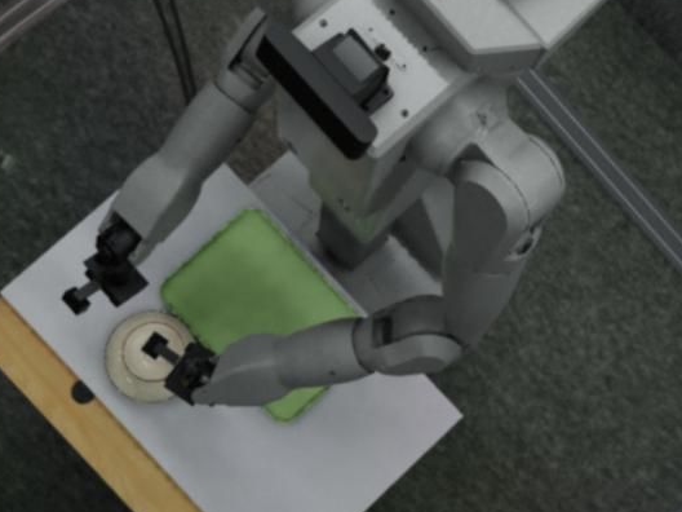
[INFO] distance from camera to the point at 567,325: 315 centimeters
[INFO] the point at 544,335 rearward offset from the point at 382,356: 117 centimeters
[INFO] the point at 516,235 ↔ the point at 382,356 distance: 44 centimeters
